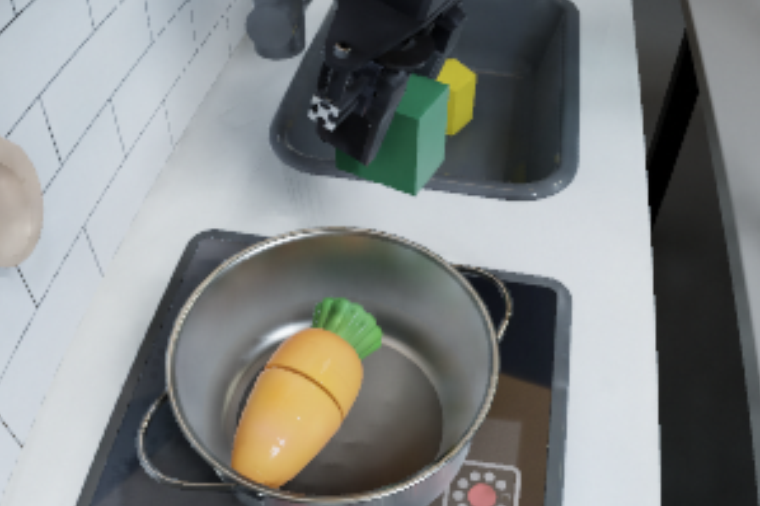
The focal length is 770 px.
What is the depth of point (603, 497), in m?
0.302
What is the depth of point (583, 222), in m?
0.408
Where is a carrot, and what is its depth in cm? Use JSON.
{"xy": [311, 392], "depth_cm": 27.3}
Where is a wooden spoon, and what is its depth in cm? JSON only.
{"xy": [1, 207], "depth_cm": 22.7}
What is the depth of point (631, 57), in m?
0.526
